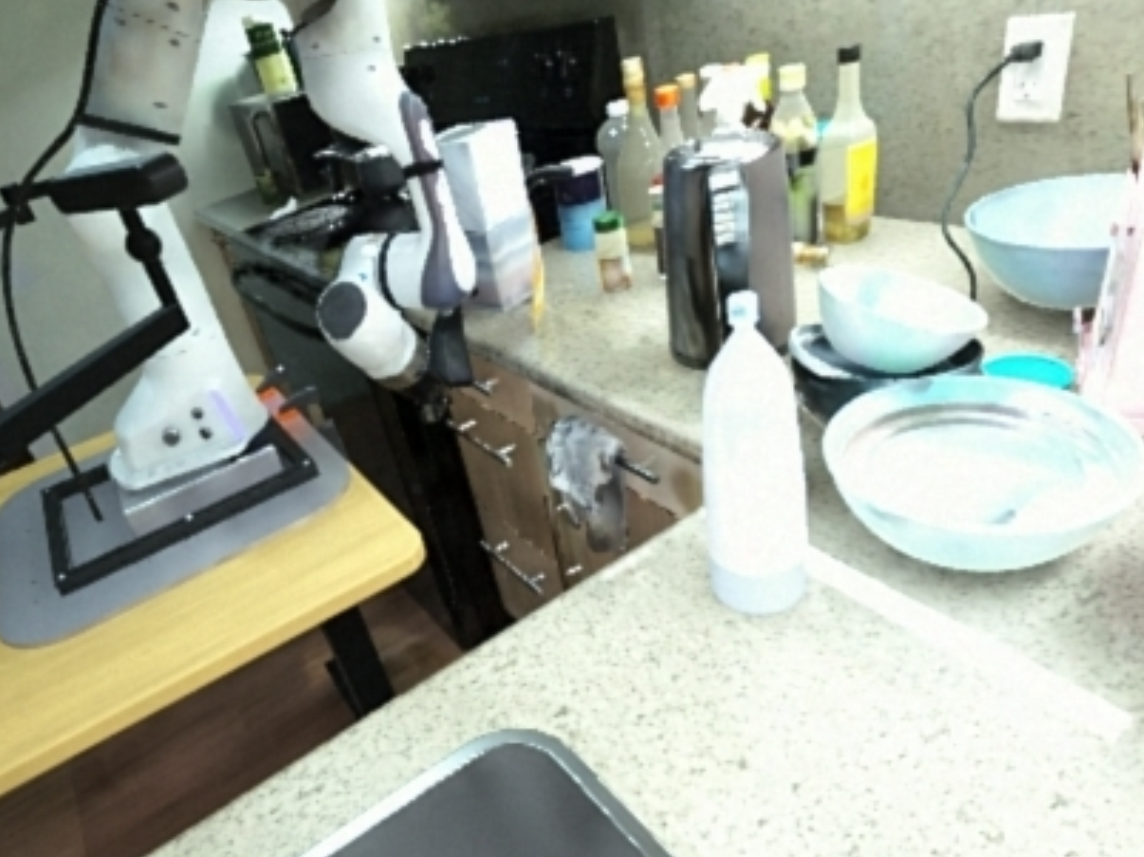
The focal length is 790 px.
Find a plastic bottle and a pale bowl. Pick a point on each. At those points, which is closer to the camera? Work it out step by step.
Plastic bottle: pixel (755, 576), depth ~ 58.2 cm
Pale bowl: pixel (923, 311), depth ~ 77.7 cm
Comparison: 58.2 < 77.7
Closer to the camera: plastic bottle
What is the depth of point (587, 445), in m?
1.003
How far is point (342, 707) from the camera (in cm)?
179.3
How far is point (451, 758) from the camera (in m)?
0.561
